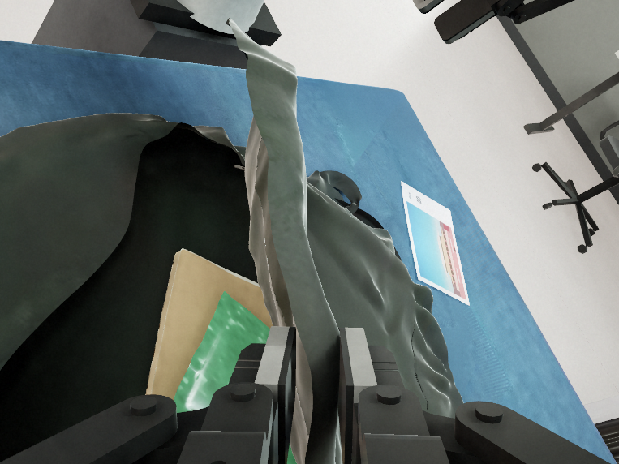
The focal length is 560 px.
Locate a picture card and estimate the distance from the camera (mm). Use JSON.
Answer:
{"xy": [427, 216], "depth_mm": 668}

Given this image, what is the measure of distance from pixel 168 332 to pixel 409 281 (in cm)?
22.7

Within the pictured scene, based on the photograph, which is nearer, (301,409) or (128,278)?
(301,409)

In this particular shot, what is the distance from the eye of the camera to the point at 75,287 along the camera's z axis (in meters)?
0.281

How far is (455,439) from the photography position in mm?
105

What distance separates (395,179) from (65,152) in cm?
41.9

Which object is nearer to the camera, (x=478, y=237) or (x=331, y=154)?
(x=331, y=154)

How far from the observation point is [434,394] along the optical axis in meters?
0.437

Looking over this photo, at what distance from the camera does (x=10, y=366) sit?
275mm

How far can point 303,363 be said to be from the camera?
0.200 metres

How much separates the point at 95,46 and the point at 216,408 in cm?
53.9

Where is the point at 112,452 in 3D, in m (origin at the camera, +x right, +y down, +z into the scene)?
(-0.033, 0.037, 0.093)

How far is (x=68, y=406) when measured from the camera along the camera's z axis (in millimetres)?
285

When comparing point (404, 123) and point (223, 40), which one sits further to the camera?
point (404, 123)

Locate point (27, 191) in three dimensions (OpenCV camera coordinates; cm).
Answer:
(-14.9, -2.1, 29.6)

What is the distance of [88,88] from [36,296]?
0.643ft

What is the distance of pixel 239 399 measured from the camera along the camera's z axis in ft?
0.356

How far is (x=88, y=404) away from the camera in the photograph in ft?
0.961
